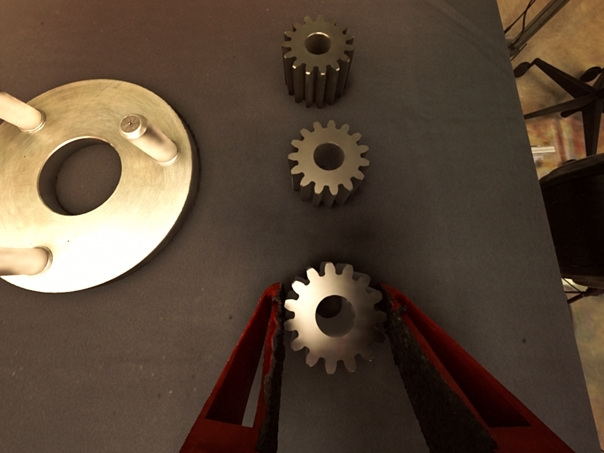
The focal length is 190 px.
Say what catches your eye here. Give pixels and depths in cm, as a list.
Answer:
- silver carrier plate [28, 262]: 10.0 cm
- swivel chair [591, 110]: 96.6 cm
- silver gear [307, 152]: 9.9 cm

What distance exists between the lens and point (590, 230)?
26.9 centimetres

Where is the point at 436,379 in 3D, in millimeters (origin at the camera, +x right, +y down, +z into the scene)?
(34, 39, 49)

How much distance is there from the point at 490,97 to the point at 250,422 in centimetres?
24.7

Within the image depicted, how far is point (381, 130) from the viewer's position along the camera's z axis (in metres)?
0.13

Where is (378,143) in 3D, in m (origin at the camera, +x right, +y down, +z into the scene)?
(0.051, -0.055, 0.127)

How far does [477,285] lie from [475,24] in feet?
0.62

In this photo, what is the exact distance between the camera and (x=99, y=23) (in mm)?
148

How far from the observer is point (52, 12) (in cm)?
15.1

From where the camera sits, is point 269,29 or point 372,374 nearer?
point 372,374

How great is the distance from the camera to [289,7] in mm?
148

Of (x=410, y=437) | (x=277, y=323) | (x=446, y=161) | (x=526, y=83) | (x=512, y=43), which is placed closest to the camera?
(x=277, y=323)

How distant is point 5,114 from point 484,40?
12.29 inches

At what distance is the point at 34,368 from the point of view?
0.11 metres

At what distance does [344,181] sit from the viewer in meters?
0.10

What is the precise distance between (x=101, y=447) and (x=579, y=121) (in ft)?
6.92

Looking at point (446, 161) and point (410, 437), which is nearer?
point (410, 437)

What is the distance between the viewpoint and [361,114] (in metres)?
0.13
